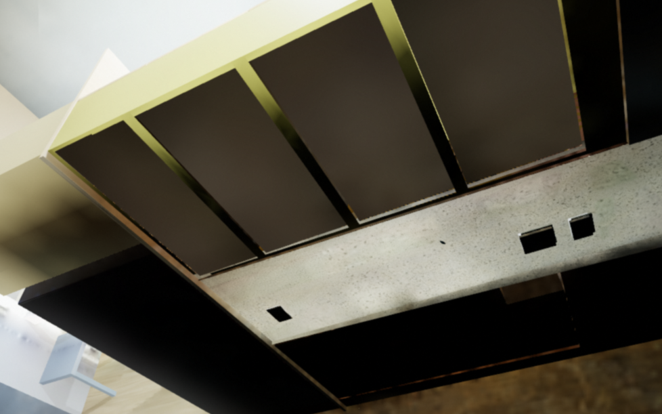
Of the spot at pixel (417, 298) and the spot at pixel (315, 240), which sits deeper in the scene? the spot at pixel (417, 298)
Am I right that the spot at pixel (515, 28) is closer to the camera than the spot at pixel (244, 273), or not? yep
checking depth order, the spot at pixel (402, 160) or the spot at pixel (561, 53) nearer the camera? the spot at pixel (561, 53)
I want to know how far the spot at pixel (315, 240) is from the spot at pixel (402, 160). 0.48 m
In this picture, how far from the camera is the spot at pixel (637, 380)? 2.38 m
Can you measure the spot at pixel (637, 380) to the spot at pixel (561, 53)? 1.83 m
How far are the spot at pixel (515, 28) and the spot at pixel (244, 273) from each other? 1.34 m
